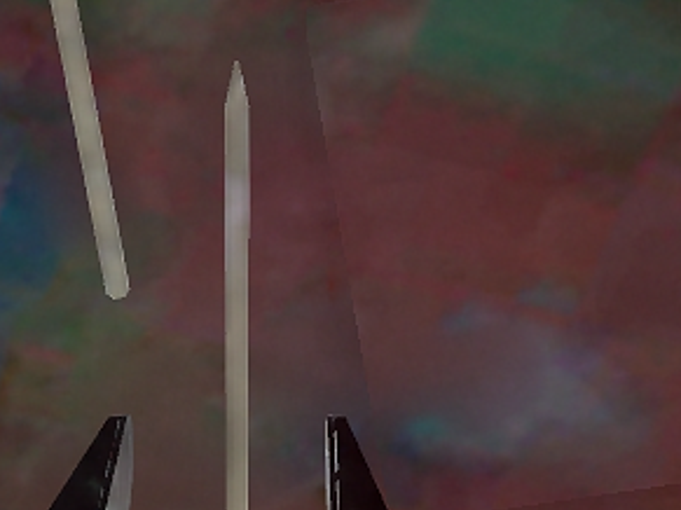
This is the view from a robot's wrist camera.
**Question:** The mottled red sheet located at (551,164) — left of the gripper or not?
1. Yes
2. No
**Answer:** 2

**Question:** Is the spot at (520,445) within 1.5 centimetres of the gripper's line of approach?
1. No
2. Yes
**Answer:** 1

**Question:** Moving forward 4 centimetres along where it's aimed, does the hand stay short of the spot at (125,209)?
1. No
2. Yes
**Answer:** 1

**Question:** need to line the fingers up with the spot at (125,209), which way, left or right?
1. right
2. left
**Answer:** 2

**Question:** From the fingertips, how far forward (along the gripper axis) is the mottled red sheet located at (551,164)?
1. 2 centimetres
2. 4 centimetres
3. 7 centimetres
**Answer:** 1

